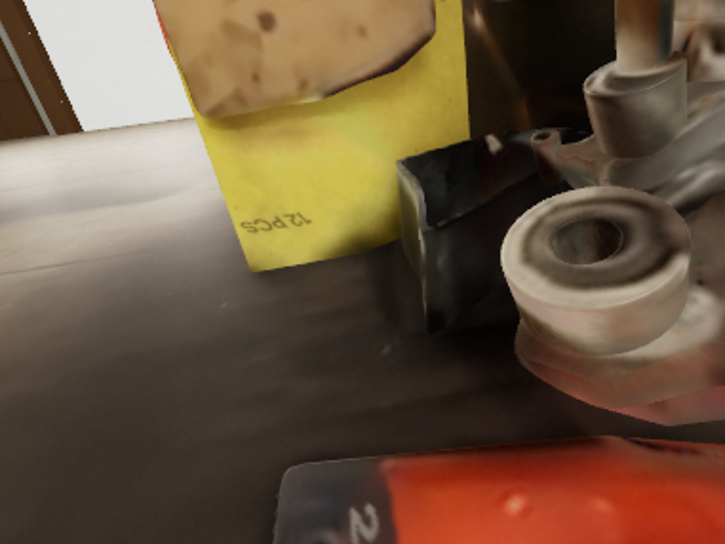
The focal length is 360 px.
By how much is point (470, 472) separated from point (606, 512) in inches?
1.30

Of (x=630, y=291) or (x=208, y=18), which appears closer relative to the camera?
(x=630, y=291)

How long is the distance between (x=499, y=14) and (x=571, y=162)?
0.129 metres

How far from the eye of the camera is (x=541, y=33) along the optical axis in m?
0.200

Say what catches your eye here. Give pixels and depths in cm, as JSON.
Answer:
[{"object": "yellow box", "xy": [339, 107], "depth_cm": 20.3}]

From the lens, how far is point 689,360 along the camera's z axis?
72 mm

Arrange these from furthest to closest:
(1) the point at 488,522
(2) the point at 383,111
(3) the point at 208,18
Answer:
(2) the point at 383,111 → (3) the point at 208,18 → (1) the point at 488,522

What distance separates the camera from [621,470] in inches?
3.92

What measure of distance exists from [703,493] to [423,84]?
0.222 meters

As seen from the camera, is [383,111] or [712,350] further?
[383,111]

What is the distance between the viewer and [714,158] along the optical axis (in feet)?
0.301

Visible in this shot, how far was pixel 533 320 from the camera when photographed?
0.281 feet

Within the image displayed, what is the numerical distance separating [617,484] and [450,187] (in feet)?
0.626

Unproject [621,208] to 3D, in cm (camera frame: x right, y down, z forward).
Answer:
(6.0, -1.6, 7.9)

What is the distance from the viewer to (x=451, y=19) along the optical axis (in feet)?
0.689

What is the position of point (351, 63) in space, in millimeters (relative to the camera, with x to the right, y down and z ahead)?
(-5, -111, 180)

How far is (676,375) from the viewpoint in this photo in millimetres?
74

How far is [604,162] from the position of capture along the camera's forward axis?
0.414 feet
